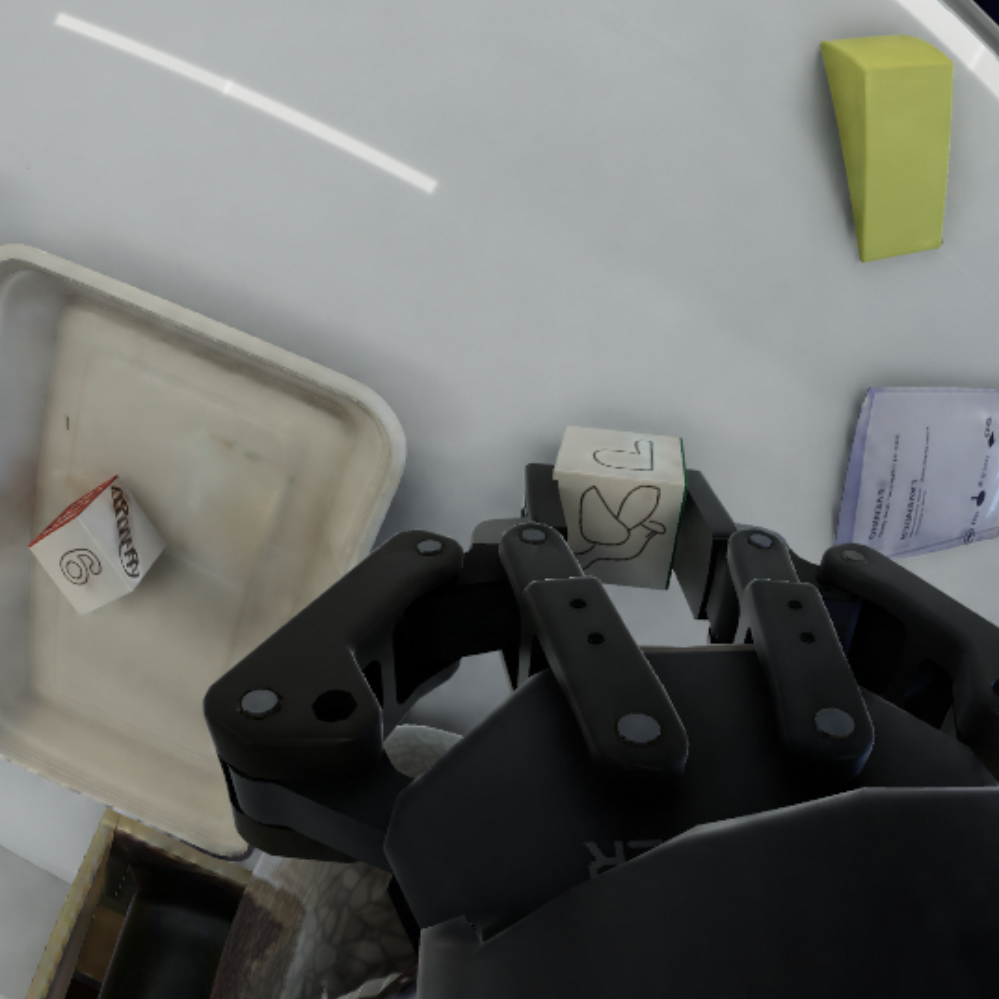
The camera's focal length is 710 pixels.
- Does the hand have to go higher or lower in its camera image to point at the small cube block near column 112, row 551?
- down
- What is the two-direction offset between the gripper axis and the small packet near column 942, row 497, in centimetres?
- right: 12.5cm, then down: 1.4cm
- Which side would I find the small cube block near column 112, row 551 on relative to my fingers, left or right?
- left
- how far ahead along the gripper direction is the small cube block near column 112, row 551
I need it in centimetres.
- approx. 1.5cm
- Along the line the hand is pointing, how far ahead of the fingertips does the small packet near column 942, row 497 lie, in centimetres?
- approx. 3.1cm
